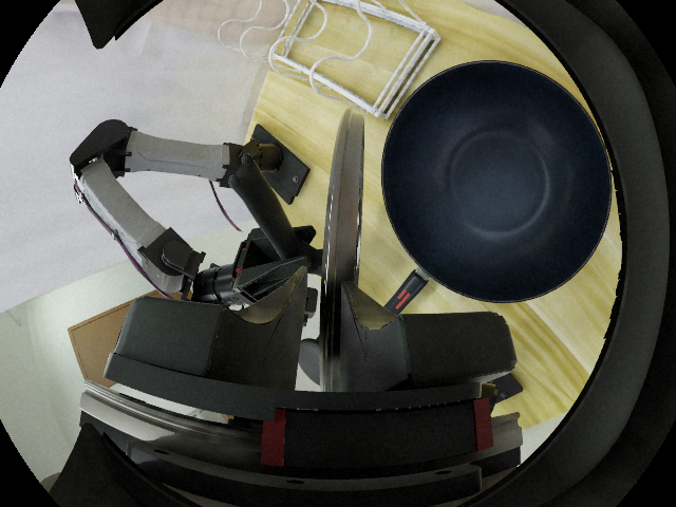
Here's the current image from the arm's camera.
**Question:** How far am I from the black frying pan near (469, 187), measured at the fingertips in cm? Return JSON.
**Answer:** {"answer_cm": 31.1}

**Question:** need to line the fingers up with the white wire dish rack near (435, 36), which way, left or right? Return JSON.
**Answer:** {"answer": "right"}

**Question:** Is the white wire dish rack near (435, 36) beyond where the jaws end up after a 49 cm advance along their pointing direction? Return JSON.
**Answer:** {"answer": false}

